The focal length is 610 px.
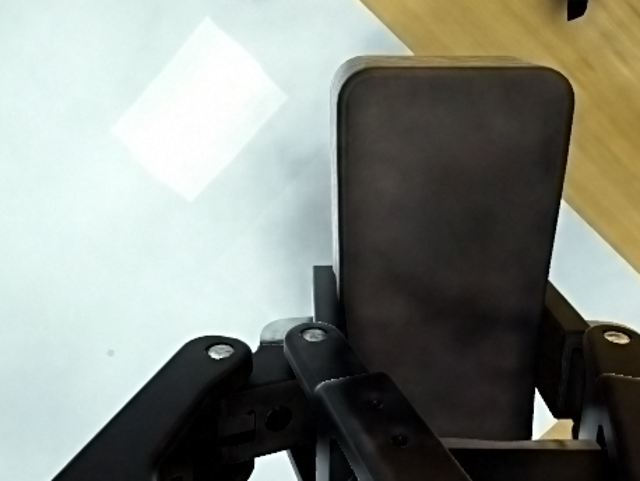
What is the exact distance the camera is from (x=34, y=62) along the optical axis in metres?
0.201

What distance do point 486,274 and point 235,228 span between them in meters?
0.107

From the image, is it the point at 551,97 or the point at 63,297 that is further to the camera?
the point at 63,297

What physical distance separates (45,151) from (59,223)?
2.6 centimetres

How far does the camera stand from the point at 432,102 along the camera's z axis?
0.127 m

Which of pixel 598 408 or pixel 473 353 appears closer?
pixel 598 408

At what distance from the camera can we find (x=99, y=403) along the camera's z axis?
24.4 centimetres

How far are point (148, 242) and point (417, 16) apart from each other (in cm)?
12.5

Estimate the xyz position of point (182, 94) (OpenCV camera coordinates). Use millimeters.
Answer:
(-47, -51, 206)

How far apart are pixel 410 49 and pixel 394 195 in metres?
0.093

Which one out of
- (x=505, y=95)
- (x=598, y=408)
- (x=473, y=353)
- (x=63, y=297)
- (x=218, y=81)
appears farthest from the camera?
(x=63, y=297)

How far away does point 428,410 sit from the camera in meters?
0.154

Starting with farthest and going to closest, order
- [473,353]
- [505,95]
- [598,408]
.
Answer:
[473,353] → [505,95] → [598,408]

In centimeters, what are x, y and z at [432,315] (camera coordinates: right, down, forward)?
(2.6, 1.7, 14.5)

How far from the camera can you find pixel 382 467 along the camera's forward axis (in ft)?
0.272

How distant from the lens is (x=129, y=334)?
235 mm

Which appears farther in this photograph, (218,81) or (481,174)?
(218,81)

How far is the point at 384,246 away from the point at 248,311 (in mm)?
106

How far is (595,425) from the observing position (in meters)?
0.106

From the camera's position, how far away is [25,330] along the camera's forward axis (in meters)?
0.233

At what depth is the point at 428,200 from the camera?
135 mm

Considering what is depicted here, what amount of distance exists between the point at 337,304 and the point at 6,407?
169 mm

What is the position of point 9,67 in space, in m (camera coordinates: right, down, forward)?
(-0.106, -0.059, 0.202)
